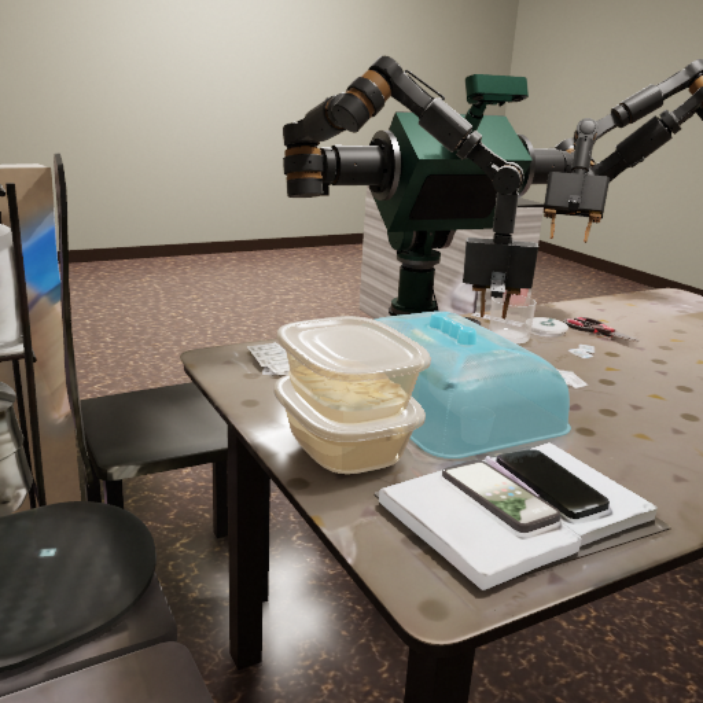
Input: the open notebook located at <474, 554> vs the plastic food container located at <305, 394>, which is further away
Output: the plastic food container
Input: Quick one: depth of the black chair seat located at <177, 433>?
Output: 1.71 m
Input: How much farther away does point <389, 213> sit than point <493, 257>?
Output: 0.39 m
Input: Is point <132, 667> nearer to the camera than point <481, 243>, or the other way round?
Output: point <132, 667>
